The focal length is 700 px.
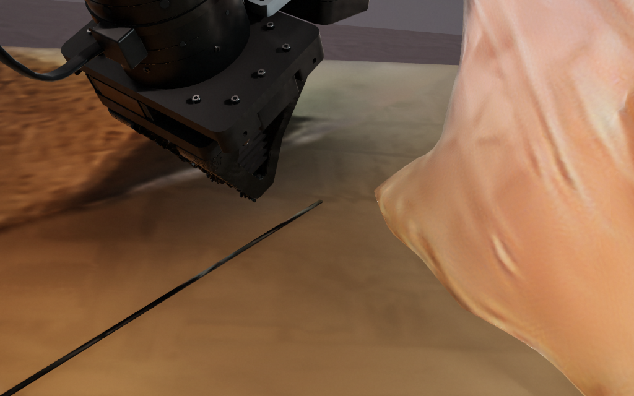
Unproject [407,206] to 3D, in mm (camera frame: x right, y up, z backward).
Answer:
(53, -5, -406)

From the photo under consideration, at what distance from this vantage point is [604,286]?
321 mm

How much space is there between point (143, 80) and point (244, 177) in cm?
7.5

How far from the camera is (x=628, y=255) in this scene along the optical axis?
12.15 inches

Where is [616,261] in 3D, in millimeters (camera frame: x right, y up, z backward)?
(135, -29, -313)

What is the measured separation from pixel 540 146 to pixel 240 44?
0.497ft

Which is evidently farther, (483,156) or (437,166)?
(437,166)

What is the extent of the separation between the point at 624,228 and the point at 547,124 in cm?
6.0

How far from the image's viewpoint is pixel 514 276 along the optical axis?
34.3 centimetres

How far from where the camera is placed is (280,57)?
27.9 centimetres

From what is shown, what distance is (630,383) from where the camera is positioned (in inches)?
12.19

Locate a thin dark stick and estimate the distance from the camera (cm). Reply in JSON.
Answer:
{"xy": [264, 236], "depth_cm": 41.0}

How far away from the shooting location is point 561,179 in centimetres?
32.2

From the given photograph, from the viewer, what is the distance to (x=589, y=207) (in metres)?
0.318

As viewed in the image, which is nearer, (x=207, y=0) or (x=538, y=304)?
(x=207, y=0)

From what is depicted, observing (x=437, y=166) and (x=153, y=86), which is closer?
(x=153, y=86)

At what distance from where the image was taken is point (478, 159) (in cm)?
37.4

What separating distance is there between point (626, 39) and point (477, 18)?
0.120 meters
